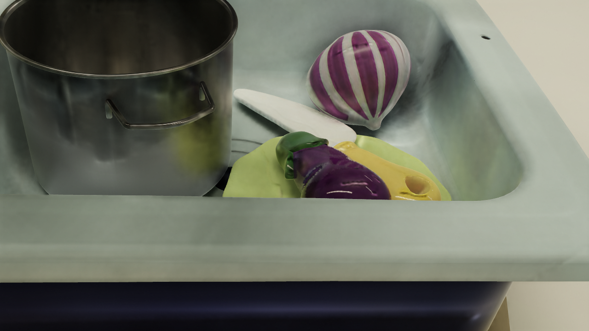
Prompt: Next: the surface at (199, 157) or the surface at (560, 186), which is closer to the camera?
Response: surface at (560, 186)

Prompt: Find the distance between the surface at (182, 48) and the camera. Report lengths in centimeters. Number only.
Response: 31.2

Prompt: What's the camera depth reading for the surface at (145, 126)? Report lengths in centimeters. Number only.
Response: 21.6

